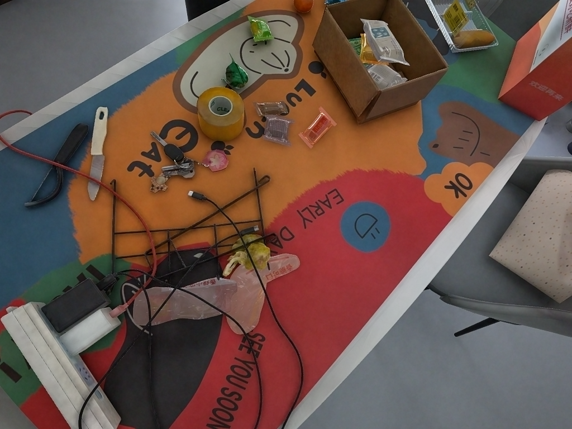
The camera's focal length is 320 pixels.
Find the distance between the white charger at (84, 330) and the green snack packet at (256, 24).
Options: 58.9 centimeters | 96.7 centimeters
58.9 centimeters
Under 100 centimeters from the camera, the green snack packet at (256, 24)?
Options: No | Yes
Yes
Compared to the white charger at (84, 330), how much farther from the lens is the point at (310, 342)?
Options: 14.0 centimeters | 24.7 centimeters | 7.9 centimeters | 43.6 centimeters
7.9 centimeters
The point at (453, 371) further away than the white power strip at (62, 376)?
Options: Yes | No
Yes
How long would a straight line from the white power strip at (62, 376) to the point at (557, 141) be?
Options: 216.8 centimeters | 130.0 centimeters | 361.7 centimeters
216.8 centimeters
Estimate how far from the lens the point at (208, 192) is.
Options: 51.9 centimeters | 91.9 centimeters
51.9 centimeters
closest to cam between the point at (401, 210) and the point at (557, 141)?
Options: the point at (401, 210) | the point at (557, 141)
the point at (401, 210)
